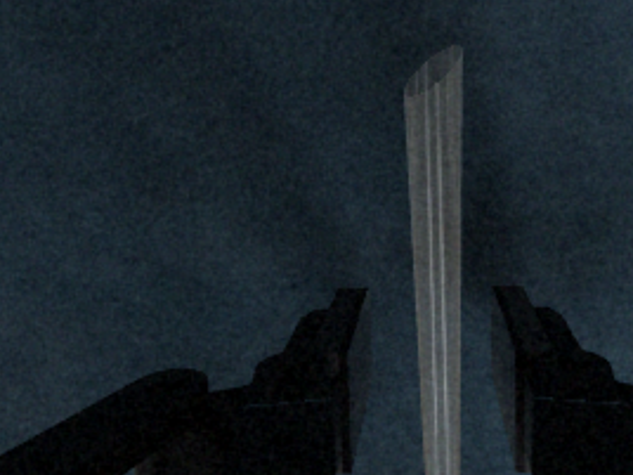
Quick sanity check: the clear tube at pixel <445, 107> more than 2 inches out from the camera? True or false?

true

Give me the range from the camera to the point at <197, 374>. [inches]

4.6

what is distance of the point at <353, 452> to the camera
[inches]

5.1

